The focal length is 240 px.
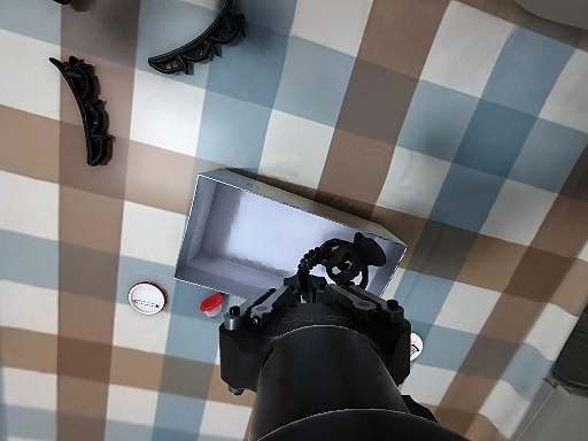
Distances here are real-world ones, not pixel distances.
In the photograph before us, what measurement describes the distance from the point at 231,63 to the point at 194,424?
0.464 m

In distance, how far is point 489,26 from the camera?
0.219m

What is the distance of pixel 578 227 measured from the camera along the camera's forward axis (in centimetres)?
27.6

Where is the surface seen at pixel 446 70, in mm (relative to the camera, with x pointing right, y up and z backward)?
(146, 144, -229)

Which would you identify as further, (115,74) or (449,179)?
(449,179)

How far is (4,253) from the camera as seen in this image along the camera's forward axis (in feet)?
0.871

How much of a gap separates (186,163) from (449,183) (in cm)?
28.1

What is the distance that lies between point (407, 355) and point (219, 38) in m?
0.270

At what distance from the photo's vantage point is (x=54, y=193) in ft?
0.820

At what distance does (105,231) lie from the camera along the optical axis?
26.3 centimetres

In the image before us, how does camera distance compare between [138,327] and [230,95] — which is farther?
[138,327]

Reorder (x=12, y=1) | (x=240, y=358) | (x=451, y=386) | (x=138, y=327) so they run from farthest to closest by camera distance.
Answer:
(x=451, y=386)
(x=138, y=327)
(x=12, y=1)
(x=240, y=358)

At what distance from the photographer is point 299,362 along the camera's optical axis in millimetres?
71

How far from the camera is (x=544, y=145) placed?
0.250m

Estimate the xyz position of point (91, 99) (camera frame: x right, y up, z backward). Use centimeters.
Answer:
(-19.3, 11.6, -22.8)

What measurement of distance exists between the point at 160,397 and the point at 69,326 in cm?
15.0

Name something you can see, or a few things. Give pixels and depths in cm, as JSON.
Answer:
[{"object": "long black hair clip", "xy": [78, 77], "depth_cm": 21.4}, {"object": "black coil hair tie", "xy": [316, 250], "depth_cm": 22.2}, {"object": "red rimmed pin badge", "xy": [142, 301], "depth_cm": 28.3}]

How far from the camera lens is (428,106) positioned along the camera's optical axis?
237 millimetres
